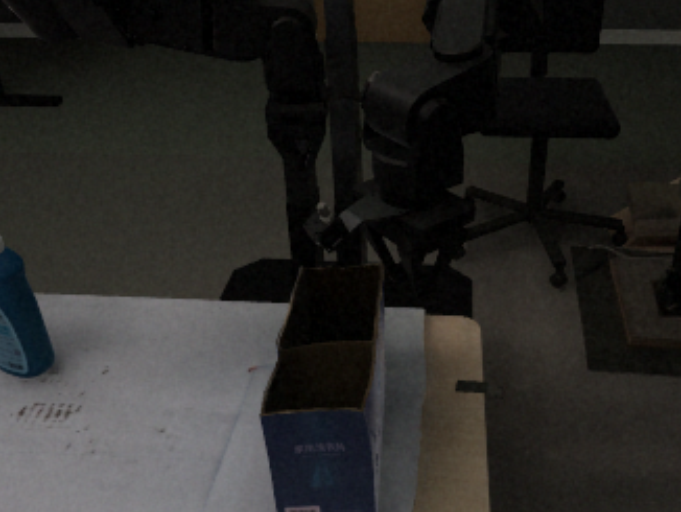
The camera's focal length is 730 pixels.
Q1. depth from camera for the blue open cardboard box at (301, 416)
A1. Around 0.65 meters.

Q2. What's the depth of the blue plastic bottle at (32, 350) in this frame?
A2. Around 0.94 meters.

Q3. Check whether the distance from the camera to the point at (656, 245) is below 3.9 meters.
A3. Yep.

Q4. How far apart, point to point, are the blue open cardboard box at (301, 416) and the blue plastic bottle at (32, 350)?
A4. Around 0.45 meters.

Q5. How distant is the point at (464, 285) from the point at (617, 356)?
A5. Around 0.48 meters.

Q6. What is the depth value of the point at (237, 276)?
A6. Around 1.87 meters.

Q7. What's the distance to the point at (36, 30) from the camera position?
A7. Around 0.91 meters.

